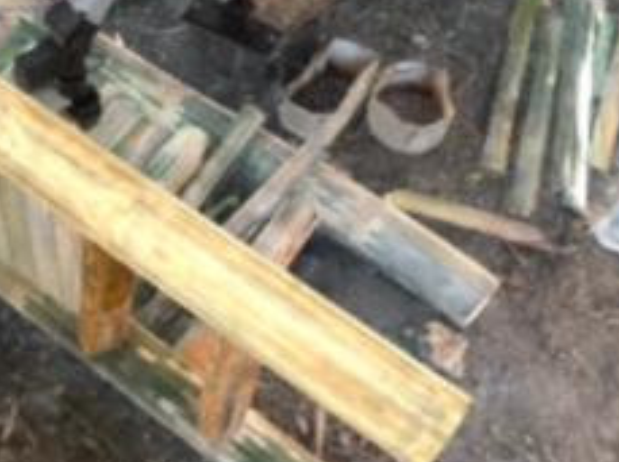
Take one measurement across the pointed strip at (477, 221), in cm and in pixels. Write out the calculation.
Actual span ≈ 33.4 cm
Opposite edges: (381, 194), (545, 240)
Span in the image = √((545 − 381)² + (240 − 194)²) = 170 px
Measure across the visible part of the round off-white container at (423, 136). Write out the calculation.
Actual span ≈ 17.0 cm
Opposite edges: (368, 122), (452, 105)
Span in the image = √((452 − 368)² + (122 − 105)²) = 86 px
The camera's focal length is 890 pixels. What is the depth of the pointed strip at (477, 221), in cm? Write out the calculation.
Distance = focal length × actual span / span in the image = 890 × 33.4 / 170 = 174.9 cm
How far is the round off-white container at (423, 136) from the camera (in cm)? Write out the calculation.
Distance = focal length × actual span / span in the image = 890 × 17.0 / 86 = 175.9 cm
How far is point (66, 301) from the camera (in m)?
1.517
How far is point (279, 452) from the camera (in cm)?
143.9
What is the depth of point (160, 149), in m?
1.750
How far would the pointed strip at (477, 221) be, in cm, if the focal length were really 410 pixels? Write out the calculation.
Distance = focal length × actual span / span in the image = 410 × 33.4 / 170 = 80.6 cm
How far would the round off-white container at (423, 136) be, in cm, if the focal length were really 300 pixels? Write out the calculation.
Distance = focal length × actual span / span in the image = 300 × 17.0 / 86 = 59.3 cm
